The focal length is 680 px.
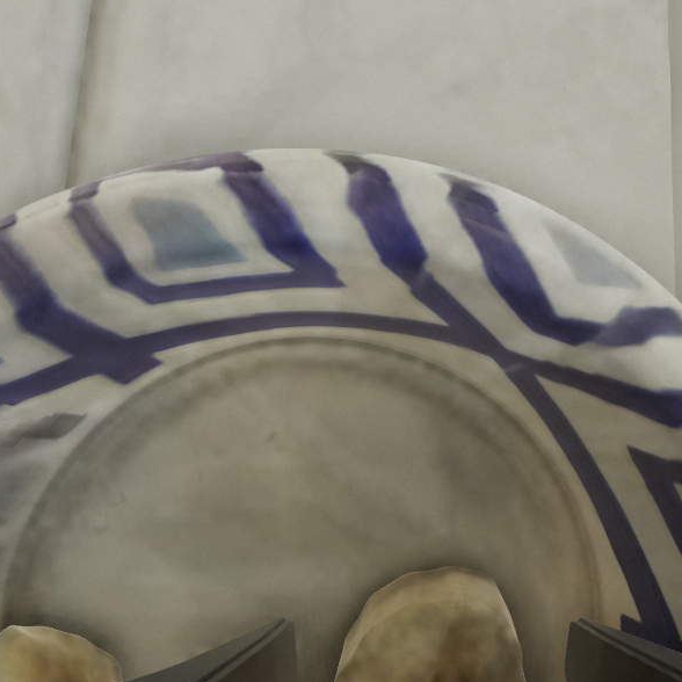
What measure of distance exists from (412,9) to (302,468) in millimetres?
88

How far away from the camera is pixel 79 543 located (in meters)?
0.12

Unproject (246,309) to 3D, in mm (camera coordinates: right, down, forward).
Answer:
(-14, -5, 105)

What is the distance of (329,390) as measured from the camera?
123 millimetres

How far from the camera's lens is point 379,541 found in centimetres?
12.4

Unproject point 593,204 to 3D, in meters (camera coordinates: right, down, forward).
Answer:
(0.049, -0.027, 0.125)

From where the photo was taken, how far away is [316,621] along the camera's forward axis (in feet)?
0.41

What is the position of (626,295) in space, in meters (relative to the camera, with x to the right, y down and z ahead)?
(0.037, -0.006, 0.083)

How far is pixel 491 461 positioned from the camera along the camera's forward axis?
123 mm

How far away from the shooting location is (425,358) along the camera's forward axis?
117mm

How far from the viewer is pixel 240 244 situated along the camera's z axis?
3.41 inches

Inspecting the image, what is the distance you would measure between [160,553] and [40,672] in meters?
0.02

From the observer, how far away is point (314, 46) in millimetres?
124

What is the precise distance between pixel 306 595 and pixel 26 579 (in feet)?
0.15

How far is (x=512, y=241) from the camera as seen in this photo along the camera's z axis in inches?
3.28

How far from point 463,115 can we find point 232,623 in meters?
0.10
